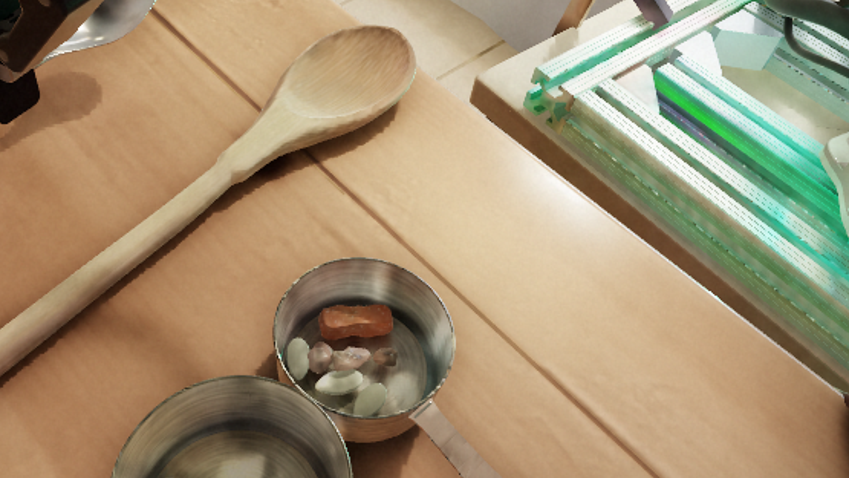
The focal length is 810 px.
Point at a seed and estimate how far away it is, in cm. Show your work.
Pixel: (352, 380)
Opposite edges: (315, 384), (362, 380)
Size in the image = sqrt((362 - 315)^2 + (384 - 380)^2) = 47 px
Real size ≈ 1.7 cm
Depth = focal length * real size / size in the image = 810 * 1.7 / 47 = 29.3 cm
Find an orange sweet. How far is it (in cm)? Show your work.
Pixel: (348, 316)
Opposite edges: (319, 323), (391, 317)
Size in the image = sqrt((391 - 319)^2 + (323 - 317)^2) = 72 px
Real size ≈ 2.6 cm
Depth = focal length * real size / size in the image = 810 * 2.6 / 72 = 29.2 cm
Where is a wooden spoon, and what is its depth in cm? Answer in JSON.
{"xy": [367, 63], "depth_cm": 39.2}
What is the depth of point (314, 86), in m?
0.382
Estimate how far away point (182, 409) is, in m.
0.260
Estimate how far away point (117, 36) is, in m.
0.368
